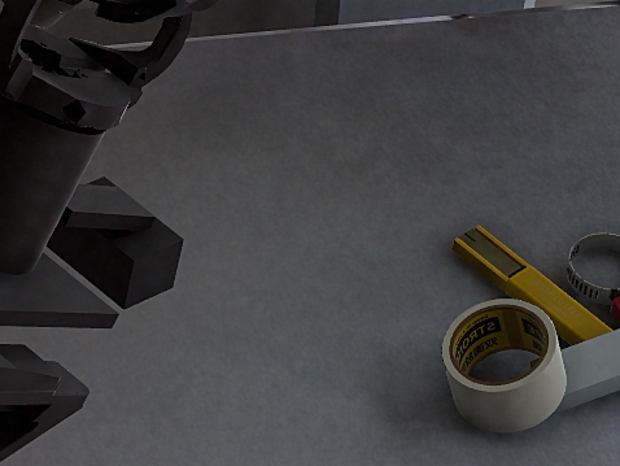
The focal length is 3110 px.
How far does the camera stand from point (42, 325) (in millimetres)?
1000

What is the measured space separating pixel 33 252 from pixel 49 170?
1.28 inches

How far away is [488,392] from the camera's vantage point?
50.39 inches

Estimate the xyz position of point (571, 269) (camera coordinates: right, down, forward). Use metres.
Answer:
(0.115, 0.016, 1.366)

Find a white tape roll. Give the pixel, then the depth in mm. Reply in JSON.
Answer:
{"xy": [493, 331], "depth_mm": 1318}

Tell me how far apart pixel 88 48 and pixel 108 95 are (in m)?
0.038

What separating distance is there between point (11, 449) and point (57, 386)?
0.029m

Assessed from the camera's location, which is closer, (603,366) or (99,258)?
(99,258)

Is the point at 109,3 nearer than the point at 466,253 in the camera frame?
Yes

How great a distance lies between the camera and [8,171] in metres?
0.993

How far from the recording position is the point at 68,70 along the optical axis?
1.025 m

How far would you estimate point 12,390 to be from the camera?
1.000 meters

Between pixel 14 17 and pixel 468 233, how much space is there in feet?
1.491

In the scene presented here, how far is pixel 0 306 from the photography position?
0.981 metres

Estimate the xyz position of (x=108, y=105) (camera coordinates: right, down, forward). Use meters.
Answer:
(-0.065, -0.041, 0.997)

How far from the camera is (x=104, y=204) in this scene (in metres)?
1.079

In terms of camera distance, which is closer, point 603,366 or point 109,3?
point 109,3

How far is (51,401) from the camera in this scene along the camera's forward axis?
102.0 centimetres
